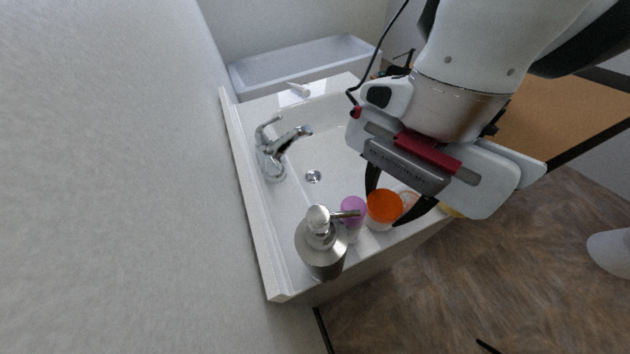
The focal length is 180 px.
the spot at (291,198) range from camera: 406mm.
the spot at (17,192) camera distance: 60mm.
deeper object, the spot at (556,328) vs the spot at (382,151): The spot at (556,328).
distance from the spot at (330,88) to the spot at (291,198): 462mm.
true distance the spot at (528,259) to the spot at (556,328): 309mm.
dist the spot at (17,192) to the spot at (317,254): 193mm.
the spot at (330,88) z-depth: 664mm.
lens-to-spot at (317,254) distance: 204mm.
